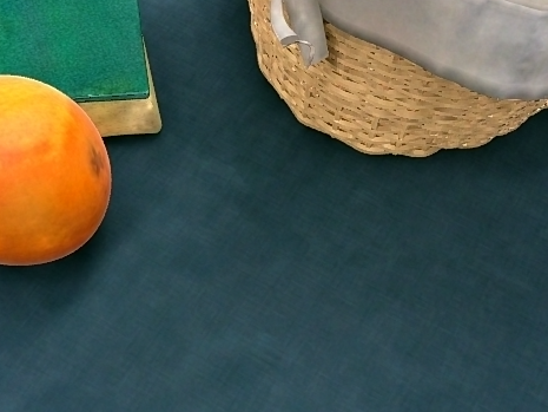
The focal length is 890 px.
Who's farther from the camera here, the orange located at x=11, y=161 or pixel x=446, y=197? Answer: Pixel x=446, y=197.
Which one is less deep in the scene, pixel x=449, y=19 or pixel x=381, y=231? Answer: Pixel x=449, y=19.
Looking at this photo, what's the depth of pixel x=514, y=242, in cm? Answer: 40.4 centimeters.
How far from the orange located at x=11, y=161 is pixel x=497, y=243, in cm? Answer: 21.6 centimeters.
